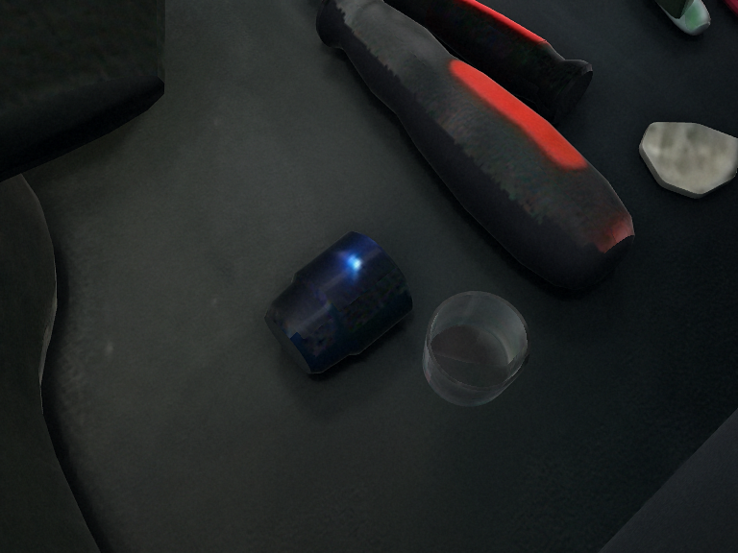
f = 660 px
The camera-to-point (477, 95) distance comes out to 0.156 meters.
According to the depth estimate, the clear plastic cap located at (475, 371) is 0.152 meters from the camera.
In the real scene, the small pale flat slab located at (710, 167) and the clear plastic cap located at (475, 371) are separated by 0.088 meters, point to point.
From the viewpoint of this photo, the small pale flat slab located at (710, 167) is 0.177 meters away.
